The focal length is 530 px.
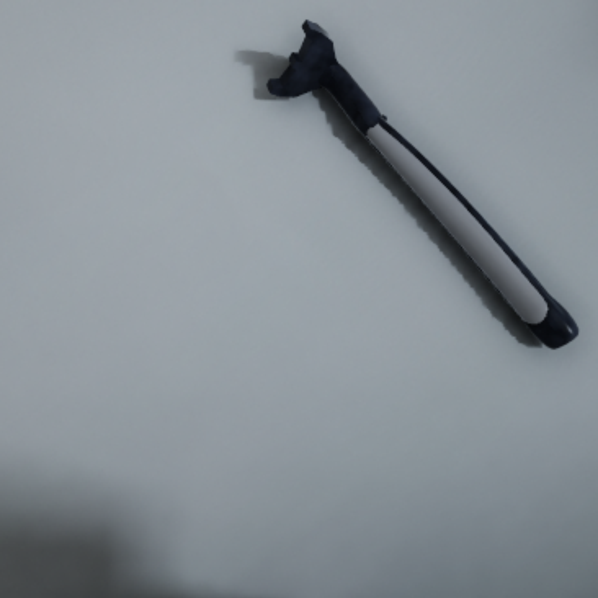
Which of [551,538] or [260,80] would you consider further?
[260,80]

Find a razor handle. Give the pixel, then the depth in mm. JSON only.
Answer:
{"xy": [490, 252], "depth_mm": 146}

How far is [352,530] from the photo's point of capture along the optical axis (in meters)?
0.142

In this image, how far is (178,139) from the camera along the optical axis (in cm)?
15.9

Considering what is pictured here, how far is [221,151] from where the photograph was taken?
15.9cm

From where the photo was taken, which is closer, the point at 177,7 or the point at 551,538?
the point at 551,538

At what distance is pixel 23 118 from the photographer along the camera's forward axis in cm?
15.9

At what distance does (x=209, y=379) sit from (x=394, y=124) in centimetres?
9.6

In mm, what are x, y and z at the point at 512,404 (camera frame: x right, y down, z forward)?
(59, 29, 149)

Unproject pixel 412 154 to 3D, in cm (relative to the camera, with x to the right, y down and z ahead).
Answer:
(3.3, -4.2, 15.1)

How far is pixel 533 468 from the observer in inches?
5.76

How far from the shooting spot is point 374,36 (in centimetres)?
16.8

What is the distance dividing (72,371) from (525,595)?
0.133 meters

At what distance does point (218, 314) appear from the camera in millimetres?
150

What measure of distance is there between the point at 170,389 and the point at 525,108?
0.138 metres

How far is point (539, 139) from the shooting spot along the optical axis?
16.4 cm

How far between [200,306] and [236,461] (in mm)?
44
